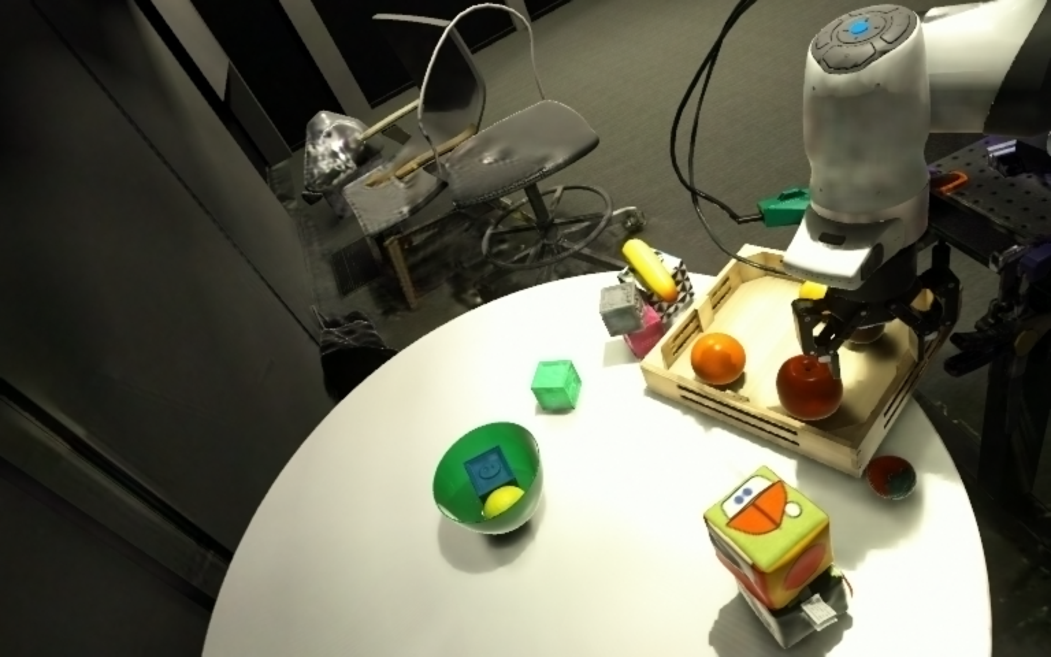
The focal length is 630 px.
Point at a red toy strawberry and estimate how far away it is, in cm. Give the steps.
Position in the image: (892, 479)
Endpoints: (891, 456), (891, 499)
Span in pixels = 499 − 456 = 43 px
Real span ≈ 4.5 cm
Distance from the camera = focal length × real span / span in pixels = 630 × 4.5 / 43 = 65.9 cm
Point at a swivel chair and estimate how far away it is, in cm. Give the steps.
Position in the image: (501, 144)
Endpoints: (523, 109), (561, 261)
Span in pixels = √((561 − 523)² + (261 − 109)²) = 157 px
Real span ≈ 56.1 cm
Distance from the camera = focal length × real span / span in pixels = 630 × 56.1 / 157 = 225.1 cm
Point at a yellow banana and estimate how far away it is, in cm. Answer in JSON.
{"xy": [631, 249], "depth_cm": 99.4}
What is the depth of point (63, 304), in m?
1.071
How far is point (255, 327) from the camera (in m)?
2.000
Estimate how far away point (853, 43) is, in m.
0.453
